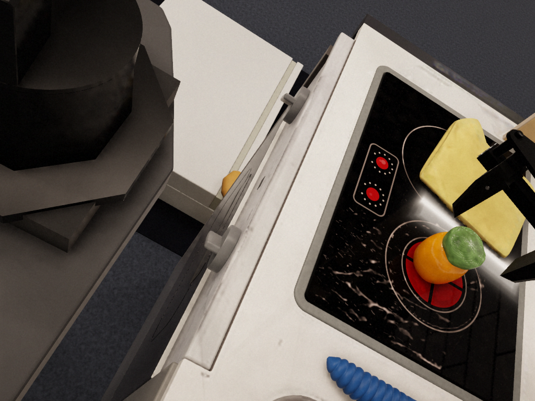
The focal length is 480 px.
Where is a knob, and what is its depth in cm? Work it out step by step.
Position in the image: (233, 234)
Edges: (206, 266), (229, 226)
Span in the image = sqrt((229 - 206)^2 + (266 - 226)^2) = 46 px
Physical span: about 3.6 cm
Depth = focal length * physical span / span in the image = 480 * 3.6 / 46 = 37.6 cm
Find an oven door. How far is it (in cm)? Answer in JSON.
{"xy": [228, 213], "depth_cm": 52.0}
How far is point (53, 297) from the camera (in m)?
0.259
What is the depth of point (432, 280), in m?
0.376
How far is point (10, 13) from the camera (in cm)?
17.3
